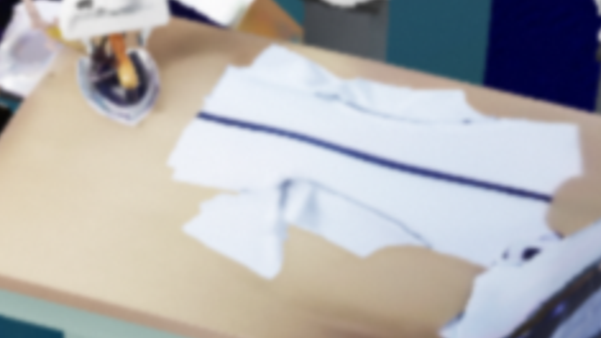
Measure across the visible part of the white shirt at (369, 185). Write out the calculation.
Physical span: about 70.0 cm
Edge pixels: (179, 139), (549, 229)
Span in pixels = sqrt((549 - 179)^2 + (229 - 139)^2) = 381 px
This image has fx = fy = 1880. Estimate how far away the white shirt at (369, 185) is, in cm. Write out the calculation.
Depth = focal length * physical span / span in pixels = 1880 * 70.0 / 381 = 345.4 cm
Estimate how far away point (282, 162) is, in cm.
342.2
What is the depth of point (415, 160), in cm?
343.0
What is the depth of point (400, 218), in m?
3.318
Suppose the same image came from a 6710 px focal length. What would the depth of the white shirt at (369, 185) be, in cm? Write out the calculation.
Depth = focal length * physical span / span in pixels = 6710 * 70.0 / 381 = 1232.8 cm
